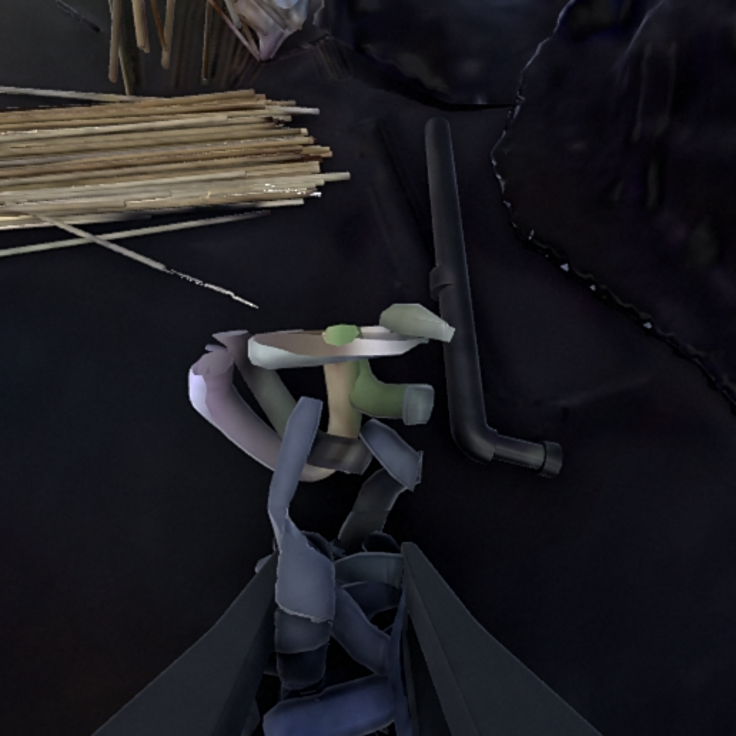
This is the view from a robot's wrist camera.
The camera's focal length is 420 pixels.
- Camera distance of the spot at (x=230, y=57)?
- approx. 0.243 metres
- Please report the distance between the lens and the black rod at (x=548, y=455).
- approx. 0.138 metres
- the depth at the spot at (x=578, y=364)?
- approx. 0.168 metres
- From where the camera sits, does the spot at (x=437, y=12) lie nearer than the spot at (x=629, y=461)?
- no
- What's the range from the camera to the thin beige stick at (x=293, y=149)?
- approx. 0.199 metres
- Let me check the distance from the black rod at (x=548, y=455) to the thin beige stick at (x=293, y=149).
- approx. 0.171 metres
- How far does the spot at (x=504, y=7) sit from the spot at (x=586, y=377)?
- approx. 0.204 metres
